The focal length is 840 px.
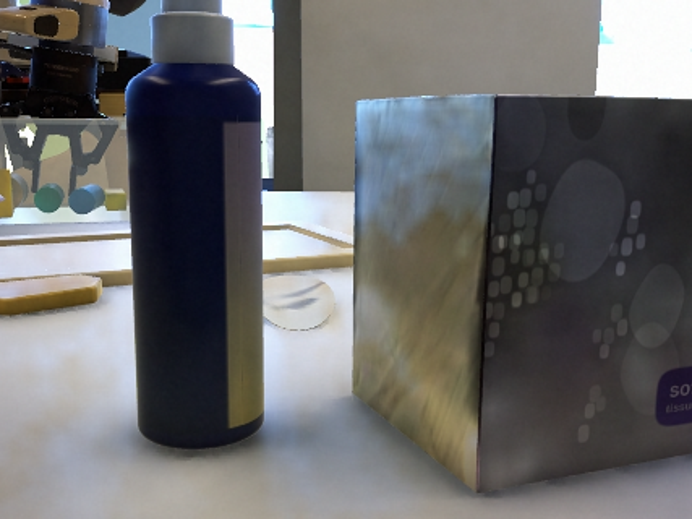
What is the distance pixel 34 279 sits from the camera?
0.57 m

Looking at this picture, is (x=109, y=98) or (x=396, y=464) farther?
(x=109, y=98)

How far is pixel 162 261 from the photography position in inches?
11.96

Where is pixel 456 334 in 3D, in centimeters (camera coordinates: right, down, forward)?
(3.8, 2.6, 28.9)

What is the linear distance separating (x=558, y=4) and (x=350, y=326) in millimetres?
2018

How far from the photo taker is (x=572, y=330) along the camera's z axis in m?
0.29

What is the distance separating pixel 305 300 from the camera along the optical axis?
56.0cm

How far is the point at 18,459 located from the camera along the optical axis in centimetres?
30.9

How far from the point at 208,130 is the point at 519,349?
131 mm

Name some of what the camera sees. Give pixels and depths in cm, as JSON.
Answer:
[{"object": "flat oval disc", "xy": [281, 297], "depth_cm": 56.9}, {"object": "tissue box", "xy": [634, 242], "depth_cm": 28.9}]

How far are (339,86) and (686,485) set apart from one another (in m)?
2.10

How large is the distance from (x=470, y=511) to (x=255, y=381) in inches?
3.89

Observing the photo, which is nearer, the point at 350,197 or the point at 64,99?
the point at 64,99

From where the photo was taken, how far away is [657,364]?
30.3 cm

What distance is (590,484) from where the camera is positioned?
292mm

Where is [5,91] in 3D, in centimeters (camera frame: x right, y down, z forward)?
(-53.0, -26.1, 131.5)

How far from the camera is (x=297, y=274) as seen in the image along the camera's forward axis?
655 mm

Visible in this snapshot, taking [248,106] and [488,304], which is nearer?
[488,304]
